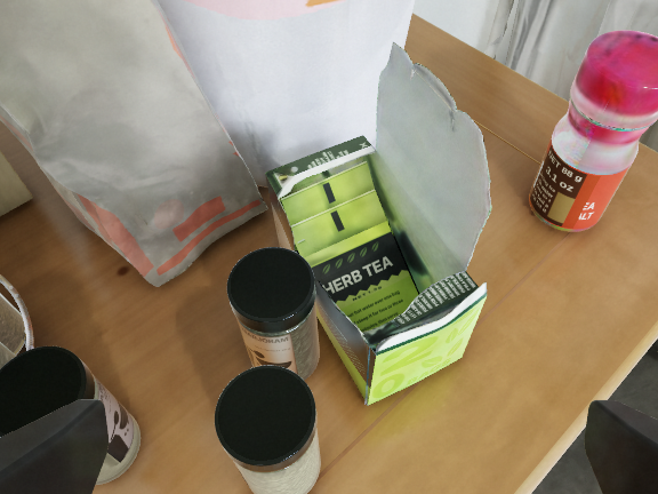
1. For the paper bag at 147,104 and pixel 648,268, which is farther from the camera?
pixel 648,268
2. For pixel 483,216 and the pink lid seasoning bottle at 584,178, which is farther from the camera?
the pink lid seasoning bottle at 584,178
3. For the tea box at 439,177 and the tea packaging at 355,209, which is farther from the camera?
the tea packaging
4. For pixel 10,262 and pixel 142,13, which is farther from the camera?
pixel 10,262
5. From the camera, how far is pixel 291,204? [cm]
35.1 cm
